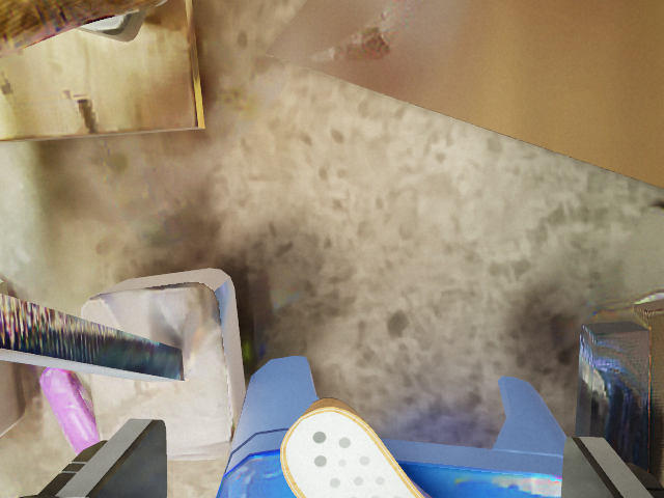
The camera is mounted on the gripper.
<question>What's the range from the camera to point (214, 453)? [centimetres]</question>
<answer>Its depth is about 56 centimetres.</answer>
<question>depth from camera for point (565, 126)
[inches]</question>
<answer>About 23 inches from the camera.</answer>
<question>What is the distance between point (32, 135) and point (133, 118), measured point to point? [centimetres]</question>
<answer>Close to 9 centimetres.</answer>
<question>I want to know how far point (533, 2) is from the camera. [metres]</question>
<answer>I'd say 0.58 metres.</answer>
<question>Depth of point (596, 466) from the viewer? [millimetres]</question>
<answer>Roughly 122 millimetres.</answer>
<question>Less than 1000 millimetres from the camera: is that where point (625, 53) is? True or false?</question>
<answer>true</answer>
